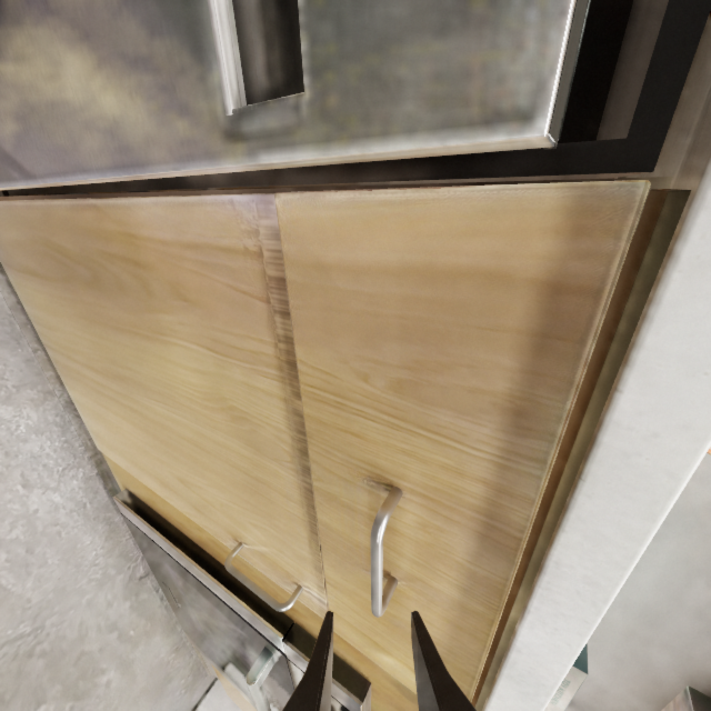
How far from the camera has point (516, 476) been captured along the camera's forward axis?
157mm

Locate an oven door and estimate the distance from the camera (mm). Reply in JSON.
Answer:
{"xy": [258, 653], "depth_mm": 530}

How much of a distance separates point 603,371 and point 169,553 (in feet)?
2.379

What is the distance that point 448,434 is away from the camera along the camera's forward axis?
0.168 m

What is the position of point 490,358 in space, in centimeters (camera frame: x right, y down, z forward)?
(5.9, 0.1, 13.9)

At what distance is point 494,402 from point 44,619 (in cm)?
112.5

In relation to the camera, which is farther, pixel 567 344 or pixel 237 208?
pixel 237 208

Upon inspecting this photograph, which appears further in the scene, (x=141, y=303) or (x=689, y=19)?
(x=141, y=303)

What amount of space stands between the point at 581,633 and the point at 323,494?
0.566 feet

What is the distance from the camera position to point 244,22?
11.5cm

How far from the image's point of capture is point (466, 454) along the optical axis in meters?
0.168

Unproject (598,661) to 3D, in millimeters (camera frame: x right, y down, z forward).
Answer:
(755, 952, 997)

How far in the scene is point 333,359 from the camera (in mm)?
190

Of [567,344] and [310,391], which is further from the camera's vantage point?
[310,391]

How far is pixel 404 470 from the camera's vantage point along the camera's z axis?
197 mm

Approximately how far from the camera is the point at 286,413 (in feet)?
0.816

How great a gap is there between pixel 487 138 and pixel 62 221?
15.96 inches

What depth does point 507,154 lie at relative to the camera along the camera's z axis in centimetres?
14.8
